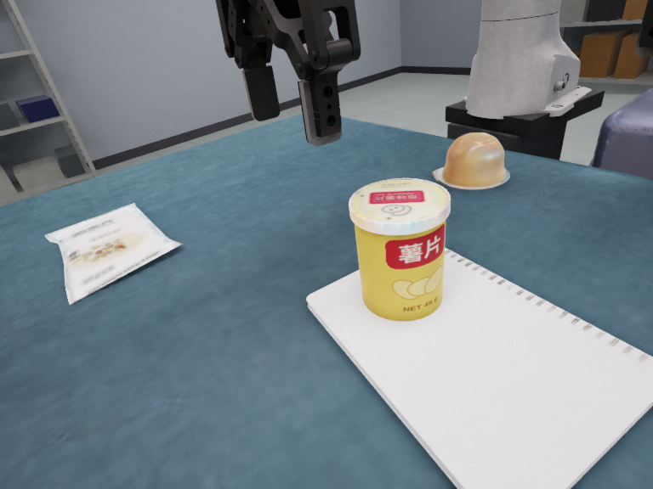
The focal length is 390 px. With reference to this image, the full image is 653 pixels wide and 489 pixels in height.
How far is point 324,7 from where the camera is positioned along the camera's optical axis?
180mm

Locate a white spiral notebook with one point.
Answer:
(494,408)

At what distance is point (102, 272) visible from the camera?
1.371ft

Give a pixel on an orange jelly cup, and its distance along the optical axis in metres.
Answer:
(472,154), 0.466 metres

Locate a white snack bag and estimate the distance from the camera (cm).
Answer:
(117,251), 44.0 cm

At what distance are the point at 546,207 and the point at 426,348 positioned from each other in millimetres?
253

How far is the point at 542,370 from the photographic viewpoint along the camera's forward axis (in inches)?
9.48

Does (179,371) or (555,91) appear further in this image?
(555,91)

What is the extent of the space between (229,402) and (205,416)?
0.017m

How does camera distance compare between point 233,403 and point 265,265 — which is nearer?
point 233,403

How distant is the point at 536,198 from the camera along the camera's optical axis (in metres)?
0.438

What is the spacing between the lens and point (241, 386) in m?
0.272

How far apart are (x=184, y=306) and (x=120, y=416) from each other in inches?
4.36

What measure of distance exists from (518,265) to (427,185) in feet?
0.421

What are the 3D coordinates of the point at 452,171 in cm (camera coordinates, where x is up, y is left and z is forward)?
(9.2, -16.0, 49.0)

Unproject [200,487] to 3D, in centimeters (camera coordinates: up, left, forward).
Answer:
(-13.7, 7.1, 21.7)

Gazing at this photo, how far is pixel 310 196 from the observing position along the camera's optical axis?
1.715 feet

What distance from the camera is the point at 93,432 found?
10.11 inches

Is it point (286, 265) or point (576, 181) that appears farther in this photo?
point (576, 181)

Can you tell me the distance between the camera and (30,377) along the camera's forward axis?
30.8cm

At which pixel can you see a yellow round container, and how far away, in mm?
(397, 282), 273 mm
